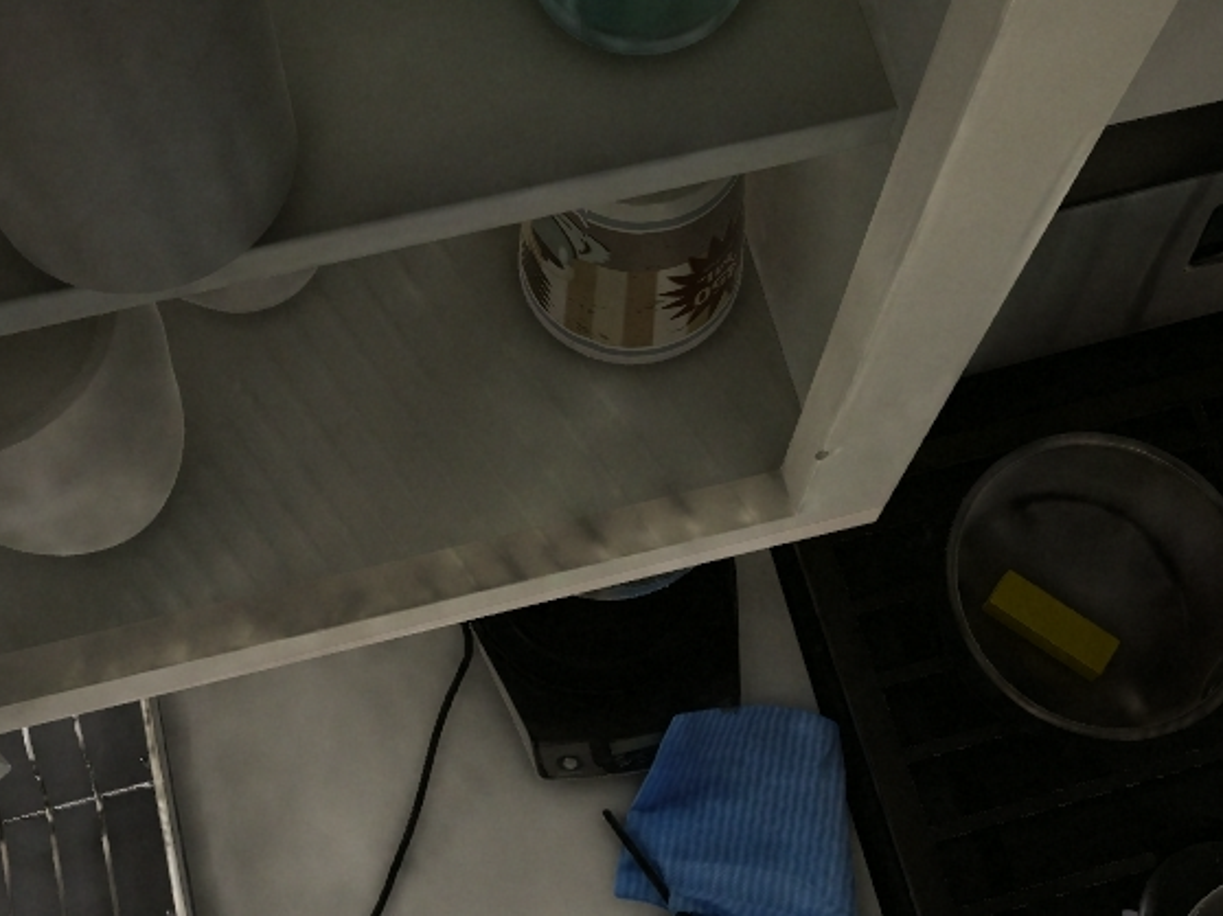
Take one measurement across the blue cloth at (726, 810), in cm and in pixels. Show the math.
Real size ≈ 14.0 cm
Edges: (629, 810), (846, 810)
Apparent size = 846 - 629 = 217 px
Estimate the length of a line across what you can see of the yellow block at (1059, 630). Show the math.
Real size ≈ 8.2 cm
Edges: (995, 589), (1106, 661)
Apparent size = √((1106 - 995)² + (661 - 589)²) = 132 px
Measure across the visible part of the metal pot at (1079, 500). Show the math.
Real size ≈ 19.3 cm
Edges: (1104, 434), (1115, 742)
Apparent size = √((1115 - 1104)² + (742 - 434)²) = 308 px
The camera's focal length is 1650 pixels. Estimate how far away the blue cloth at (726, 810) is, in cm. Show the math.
Depth = focal length × real size / apparent size = 1650 × 14.0 / 217 = 106.5 cm
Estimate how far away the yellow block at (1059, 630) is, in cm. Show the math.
Depth = focal length × real size / apparent size = 1650 × 8.2 / 132 = 102.5 cm
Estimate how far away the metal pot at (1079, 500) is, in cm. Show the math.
Depth = focal length × real size / apparent size = 1650 × 19.3 / 308 = 103.4 cm
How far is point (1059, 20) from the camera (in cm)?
32.6
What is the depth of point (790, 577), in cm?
114.5
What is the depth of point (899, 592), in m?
1.103
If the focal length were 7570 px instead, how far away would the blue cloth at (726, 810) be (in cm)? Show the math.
Depth = focal length × real size / apparent size = 7570 × 14.0 / 217 = 488.4 cm
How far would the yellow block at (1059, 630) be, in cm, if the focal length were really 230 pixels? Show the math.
Depth = focal length × real size / apparent size = 230 × 8.2 / 132 = 14.3 cm
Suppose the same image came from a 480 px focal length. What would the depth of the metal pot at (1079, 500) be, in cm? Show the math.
Depth = focal length × real size / apparent size = 480 × 19.3 / 308 = 30.1 cm
